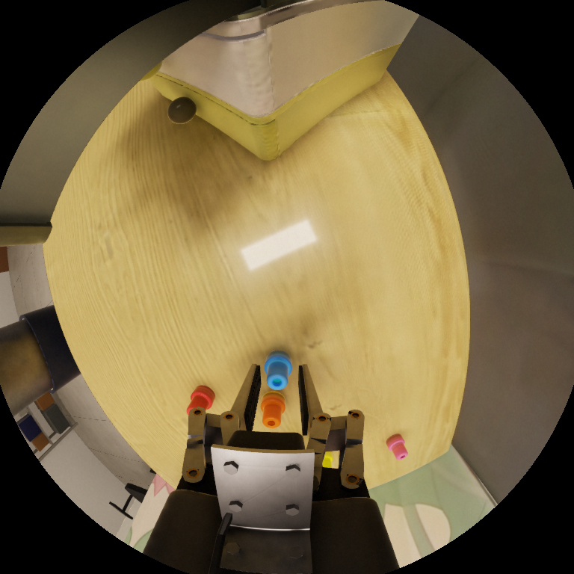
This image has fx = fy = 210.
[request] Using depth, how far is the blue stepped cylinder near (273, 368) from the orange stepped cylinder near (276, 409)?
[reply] Around 5.2cm.
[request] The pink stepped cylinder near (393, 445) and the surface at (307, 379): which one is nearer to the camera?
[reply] The surface at (307, 379).
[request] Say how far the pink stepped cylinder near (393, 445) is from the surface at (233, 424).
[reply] Around 26.0cm.
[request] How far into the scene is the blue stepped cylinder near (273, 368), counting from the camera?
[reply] Around 17.1cm.
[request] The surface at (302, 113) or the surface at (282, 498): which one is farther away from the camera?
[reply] The surface at (302, 113).
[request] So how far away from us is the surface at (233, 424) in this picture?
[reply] Around 9.3cm.
